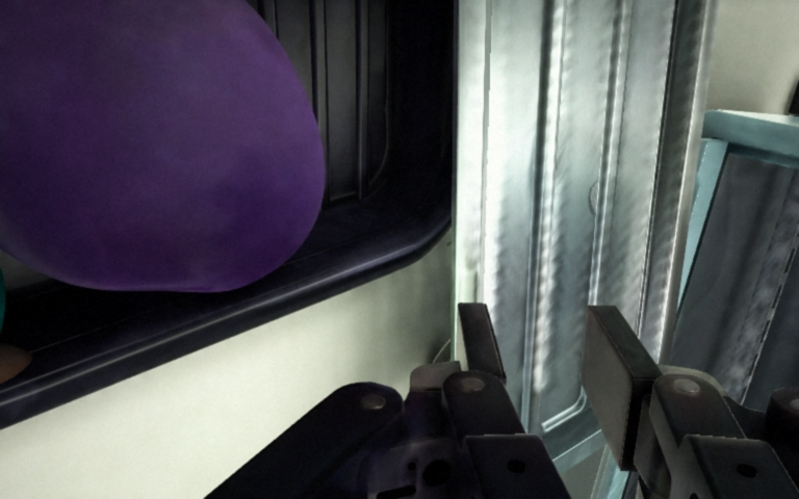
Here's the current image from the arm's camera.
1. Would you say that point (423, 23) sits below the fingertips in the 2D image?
No.
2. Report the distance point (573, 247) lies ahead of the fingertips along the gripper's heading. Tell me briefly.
95 mm.
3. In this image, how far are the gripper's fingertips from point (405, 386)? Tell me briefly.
I'd put it at 142 mm.
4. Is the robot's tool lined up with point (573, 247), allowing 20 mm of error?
No
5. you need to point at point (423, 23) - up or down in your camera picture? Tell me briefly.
In the picture, up.
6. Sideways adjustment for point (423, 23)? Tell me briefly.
I'd say 27 mm left.
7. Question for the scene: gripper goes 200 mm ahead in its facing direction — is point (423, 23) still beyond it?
No
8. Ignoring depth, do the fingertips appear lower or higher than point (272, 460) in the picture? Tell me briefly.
The fingertips are higher in the picture.
